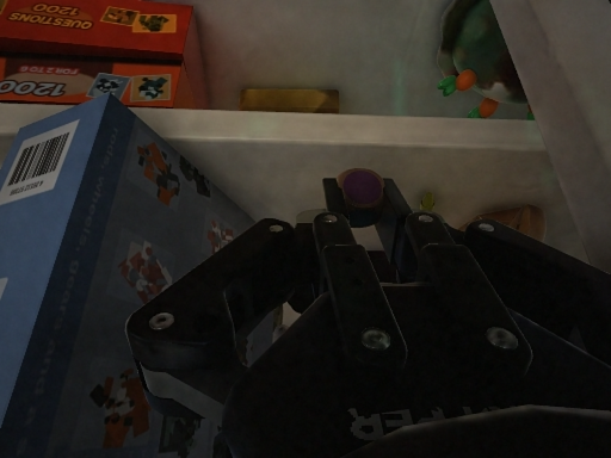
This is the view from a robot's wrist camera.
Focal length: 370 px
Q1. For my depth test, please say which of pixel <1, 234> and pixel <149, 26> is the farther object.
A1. Pixel <149, 26> sits farther back.

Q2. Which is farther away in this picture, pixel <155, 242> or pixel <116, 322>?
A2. Pixel <155, 242> is further.

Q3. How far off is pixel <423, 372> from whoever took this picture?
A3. 2.9 inches, roughly.

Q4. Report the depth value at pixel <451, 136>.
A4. 7.4 inches.

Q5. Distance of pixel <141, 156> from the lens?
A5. Looks like 6.4 inches.

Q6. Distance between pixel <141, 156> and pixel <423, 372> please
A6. 5.7 inches

